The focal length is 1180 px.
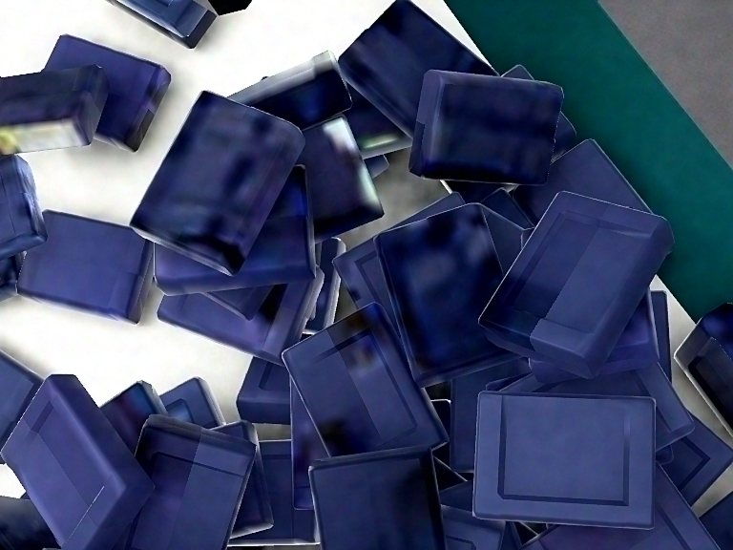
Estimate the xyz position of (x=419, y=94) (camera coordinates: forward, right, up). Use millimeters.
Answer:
(389, 17, 60)

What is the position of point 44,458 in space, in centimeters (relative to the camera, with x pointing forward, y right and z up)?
(35.1, -9.6, -5.5)

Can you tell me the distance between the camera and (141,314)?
434 millimetres

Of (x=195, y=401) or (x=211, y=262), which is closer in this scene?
(x=211, y=262)

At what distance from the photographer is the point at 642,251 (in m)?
0.307

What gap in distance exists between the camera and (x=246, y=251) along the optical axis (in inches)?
13.47

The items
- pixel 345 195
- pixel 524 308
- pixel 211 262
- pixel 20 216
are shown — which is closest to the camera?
pixel 524 308

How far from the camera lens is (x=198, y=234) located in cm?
33.4

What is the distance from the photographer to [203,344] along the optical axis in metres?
0.425

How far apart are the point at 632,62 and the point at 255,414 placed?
183 mm

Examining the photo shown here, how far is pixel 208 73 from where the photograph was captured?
45.5 cm

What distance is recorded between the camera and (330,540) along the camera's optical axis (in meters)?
0.321

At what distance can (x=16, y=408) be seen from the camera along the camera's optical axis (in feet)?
1.375

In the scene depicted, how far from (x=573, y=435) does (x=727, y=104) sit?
36.99 inches

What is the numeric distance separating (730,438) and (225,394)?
172 mm

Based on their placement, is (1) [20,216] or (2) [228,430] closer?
(2) [228,430]

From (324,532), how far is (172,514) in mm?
54

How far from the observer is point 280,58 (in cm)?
45.0

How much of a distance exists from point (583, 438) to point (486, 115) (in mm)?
116

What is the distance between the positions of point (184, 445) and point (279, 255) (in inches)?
2.43

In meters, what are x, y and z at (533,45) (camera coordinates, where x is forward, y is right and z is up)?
(0.432, 0.061, 0.084)

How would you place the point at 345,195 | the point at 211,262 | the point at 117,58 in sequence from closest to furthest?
the point at 211,262 → the point at 345,195 → the point at 117,58

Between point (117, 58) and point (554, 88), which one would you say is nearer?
point (554, 88)
